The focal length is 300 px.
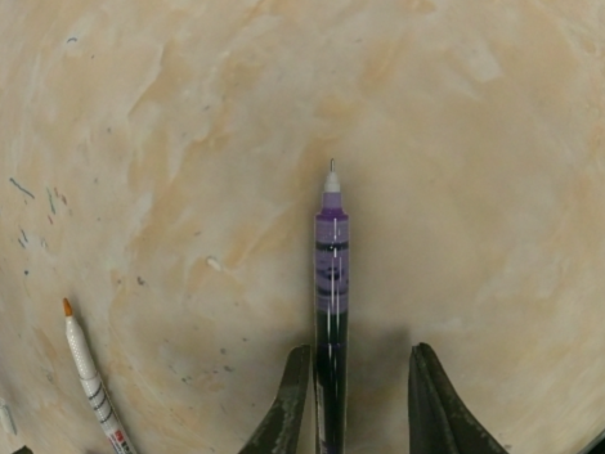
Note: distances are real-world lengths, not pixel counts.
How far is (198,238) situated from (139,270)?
2.7cm

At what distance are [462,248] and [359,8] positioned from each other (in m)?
0.081

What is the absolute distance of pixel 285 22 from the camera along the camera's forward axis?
76 mm

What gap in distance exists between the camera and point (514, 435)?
0.098 metres

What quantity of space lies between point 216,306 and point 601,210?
0.147 metres

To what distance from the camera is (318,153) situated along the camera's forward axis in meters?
0.083

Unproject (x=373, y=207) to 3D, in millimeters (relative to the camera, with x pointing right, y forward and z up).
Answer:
(20, 84, 5)

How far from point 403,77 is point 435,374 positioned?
0.083 meters

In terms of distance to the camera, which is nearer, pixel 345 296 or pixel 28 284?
pixel 345 296

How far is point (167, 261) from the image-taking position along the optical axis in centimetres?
9.3

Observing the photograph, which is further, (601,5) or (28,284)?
(28,284)

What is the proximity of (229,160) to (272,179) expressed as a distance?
0.55 inches

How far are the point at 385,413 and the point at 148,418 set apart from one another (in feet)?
0.345

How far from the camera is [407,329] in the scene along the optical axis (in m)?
0.090

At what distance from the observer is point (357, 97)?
7.9 cm

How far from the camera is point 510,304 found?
0.282 ft

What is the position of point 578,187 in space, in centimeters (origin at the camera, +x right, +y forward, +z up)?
(9.8, 7.6, 1.4)

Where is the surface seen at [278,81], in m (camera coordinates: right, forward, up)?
(-0.008, 0.080, 0.041)

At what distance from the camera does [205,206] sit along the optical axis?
0.088m

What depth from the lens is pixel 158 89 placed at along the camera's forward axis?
0.083 meters

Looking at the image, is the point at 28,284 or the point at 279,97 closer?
the point at 279,97
